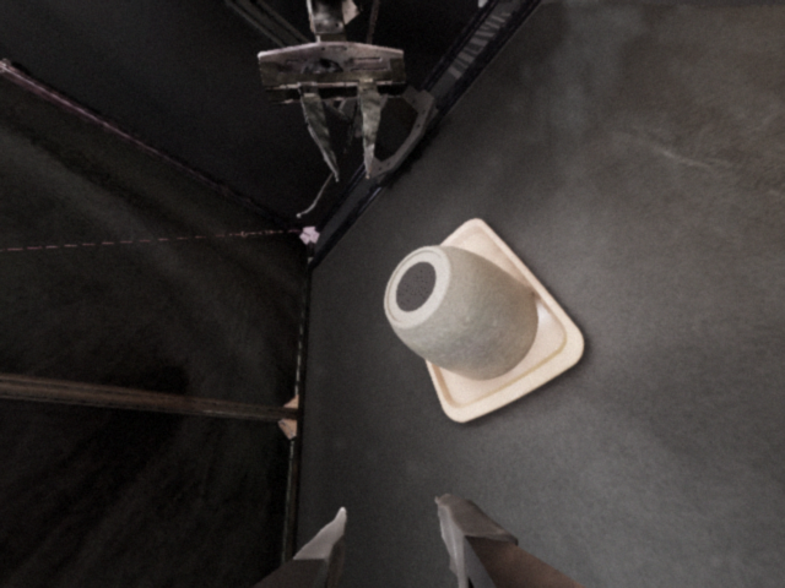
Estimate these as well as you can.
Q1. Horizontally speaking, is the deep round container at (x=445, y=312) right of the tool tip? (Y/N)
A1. Y.

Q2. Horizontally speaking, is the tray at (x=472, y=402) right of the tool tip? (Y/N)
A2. Y.

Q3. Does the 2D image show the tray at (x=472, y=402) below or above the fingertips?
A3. Above.

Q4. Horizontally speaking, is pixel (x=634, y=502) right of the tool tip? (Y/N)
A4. Y.

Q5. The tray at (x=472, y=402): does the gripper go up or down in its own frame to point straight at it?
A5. Down.

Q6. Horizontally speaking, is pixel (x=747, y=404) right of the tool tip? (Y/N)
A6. Y.

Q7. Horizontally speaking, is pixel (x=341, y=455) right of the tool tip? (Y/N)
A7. N.

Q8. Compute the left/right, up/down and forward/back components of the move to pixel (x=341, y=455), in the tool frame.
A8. 7.5 cm to the left, 13.6 cm down, 29.9 cm forward.

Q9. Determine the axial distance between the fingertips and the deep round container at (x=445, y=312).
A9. 10.0 cm.

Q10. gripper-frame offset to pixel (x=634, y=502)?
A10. 15.4 cm to the right, 4.5 cm down, 7.2 cm forward.

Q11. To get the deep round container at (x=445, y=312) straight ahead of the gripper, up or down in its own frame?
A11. Up.

